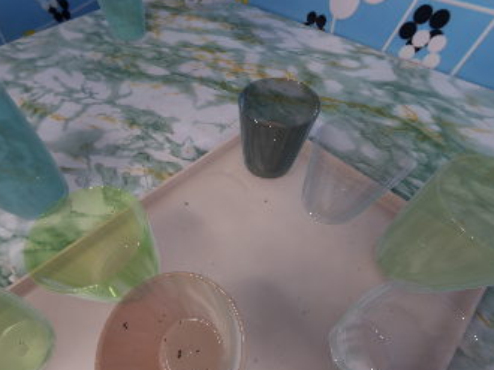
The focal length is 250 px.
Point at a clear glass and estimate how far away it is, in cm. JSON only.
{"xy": [348, 183], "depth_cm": 17.9}
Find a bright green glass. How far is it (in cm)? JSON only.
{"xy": [60, 244], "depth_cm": 17.7}
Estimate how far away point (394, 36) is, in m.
0.436
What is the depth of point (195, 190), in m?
0.267
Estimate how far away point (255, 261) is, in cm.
22.5
